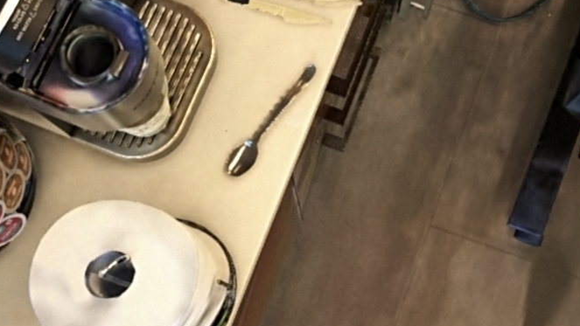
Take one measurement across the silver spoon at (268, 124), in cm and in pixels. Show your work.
Physical size ≈ 17.1 cm
Edge pixels: (229, 174), (315, 67)
Size in pixels = √((315 − 229)² + (174 − 67)²) = 137 px
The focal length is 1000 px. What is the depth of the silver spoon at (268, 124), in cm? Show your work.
Distance = focal length × physical size / size in pixels = 1000 × 17.1 / 137 = 124.8 cm
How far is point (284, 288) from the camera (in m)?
2.04
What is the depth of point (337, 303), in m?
2.04
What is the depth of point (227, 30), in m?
1.29
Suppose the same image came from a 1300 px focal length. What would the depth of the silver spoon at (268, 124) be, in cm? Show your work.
Distance = focal length × physical size / size in pixels = 1300 × 17.1 / 137 = 162.3 cm
